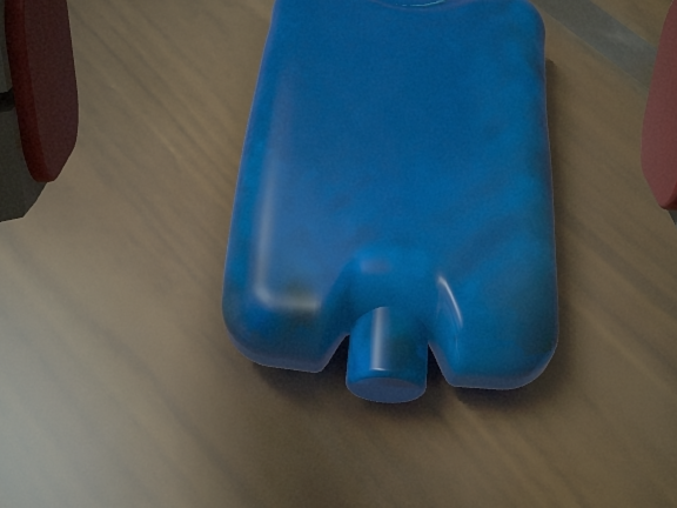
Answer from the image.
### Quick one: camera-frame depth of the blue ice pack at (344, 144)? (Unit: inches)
8.5 in

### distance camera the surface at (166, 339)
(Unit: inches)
8.5 in

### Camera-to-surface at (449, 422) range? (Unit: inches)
8.1 in

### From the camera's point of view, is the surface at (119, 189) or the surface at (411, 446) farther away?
the surface at (119, 189)

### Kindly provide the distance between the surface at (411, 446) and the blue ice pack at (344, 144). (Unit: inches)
3.2 in

